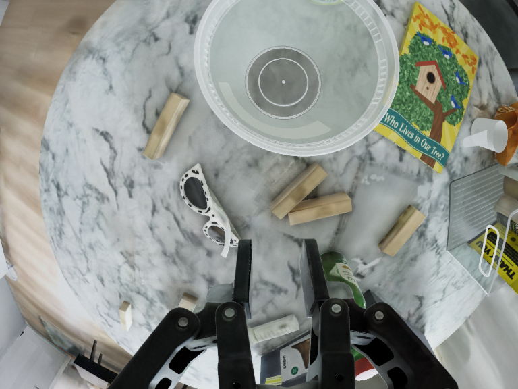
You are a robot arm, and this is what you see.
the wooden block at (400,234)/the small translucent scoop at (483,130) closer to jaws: The wooden block.
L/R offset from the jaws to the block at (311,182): Right: 4.7 centimetres.
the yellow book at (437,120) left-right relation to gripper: Right.
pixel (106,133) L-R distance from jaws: Left: 21.2 centimetres.
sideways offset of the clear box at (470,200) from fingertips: Right: 27.3 centimetres.
